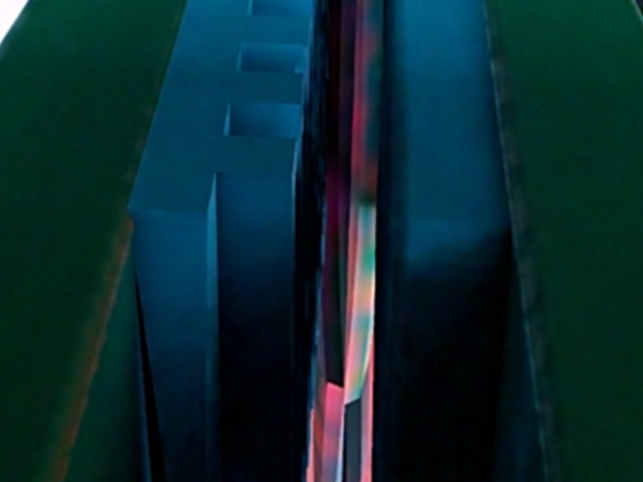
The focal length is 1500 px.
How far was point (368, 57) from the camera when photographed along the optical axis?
2.91 inches

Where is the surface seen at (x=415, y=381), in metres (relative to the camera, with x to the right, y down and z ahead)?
(0.003, 0.004, 0.040)

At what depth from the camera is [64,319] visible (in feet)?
0.110

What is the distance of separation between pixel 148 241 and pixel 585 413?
0.013m

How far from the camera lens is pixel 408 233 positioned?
0.039 meters

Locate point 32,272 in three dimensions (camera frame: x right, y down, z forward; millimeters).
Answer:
(-7, 1, 35)

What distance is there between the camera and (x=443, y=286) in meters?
0.039

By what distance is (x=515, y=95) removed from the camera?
0.142 ft

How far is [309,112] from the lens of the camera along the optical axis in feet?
0.170

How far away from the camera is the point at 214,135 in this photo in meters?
0.041

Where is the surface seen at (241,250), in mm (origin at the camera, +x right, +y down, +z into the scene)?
(-2, 0, 41)

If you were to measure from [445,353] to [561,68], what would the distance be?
1.0cm

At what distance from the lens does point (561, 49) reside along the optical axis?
4.6 cm

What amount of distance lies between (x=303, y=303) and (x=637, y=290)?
0.018 metres

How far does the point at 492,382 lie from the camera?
40 mm
